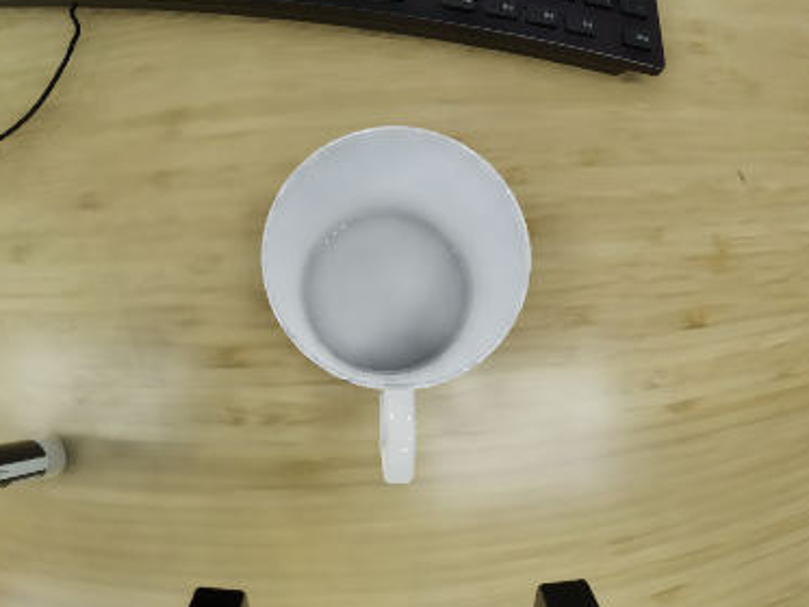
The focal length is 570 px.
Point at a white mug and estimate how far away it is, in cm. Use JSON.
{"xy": [367, 274], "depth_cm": 22.1}
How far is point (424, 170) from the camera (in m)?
0.186
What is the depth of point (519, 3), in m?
0.243
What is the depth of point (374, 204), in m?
0.222
